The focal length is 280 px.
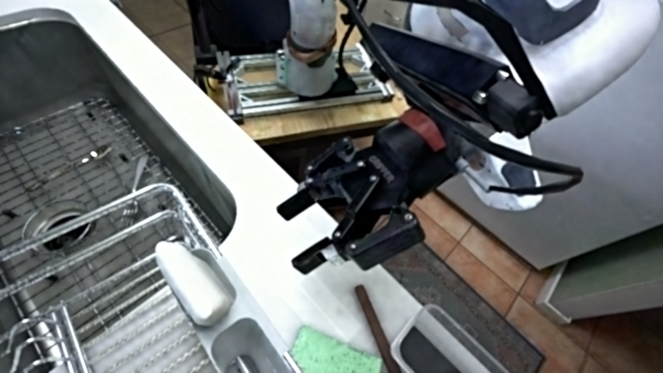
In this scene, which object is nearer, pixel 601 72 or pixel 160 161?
pixel 601 72

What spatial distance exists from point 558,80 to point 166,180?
2.455 feet

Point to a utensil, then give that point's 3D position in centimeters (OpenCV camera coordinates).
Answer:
(106, 148), at (-55.9, -9.3, 70.4)

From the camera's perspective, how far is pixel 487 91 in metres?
0.139

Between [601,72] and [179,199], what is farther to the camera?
[179,199]

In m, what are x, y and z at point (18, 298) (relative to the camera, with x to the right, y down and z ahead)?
(-0.600, 0.214, 0.543)

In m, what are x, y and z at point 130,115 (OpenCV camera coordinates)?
(-0.557, -0.198, 0.786)

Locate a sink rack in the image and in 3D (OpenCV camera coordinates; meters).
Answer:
(93, 118), at (-0.656, -0.187, 0.782)

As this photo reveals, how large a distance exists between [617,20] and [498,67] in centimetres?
16.5

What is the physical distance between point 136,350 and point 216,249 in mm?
156

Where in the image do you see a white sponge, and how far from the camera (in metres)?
(204,285), 0.231 metres

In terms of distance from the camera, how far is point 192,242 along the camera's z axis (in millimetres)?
337

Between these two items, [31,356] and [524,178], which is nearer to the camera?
[524,178]

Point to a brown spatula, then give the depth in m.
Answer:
[366, 306], 0.377 m

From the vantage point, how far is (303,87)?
2.614 feet

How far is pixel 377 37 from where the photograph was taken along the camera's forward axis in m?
0.221

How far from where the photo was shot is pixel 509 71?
0.140 m

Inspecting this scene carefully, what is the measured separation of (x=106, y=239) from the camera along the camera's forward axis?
12.82 inches

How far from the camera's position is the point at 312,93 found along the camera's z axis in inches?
31.91

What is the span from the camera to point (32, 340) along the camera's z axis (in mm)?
282

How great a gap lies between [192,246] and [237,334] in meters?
0.169
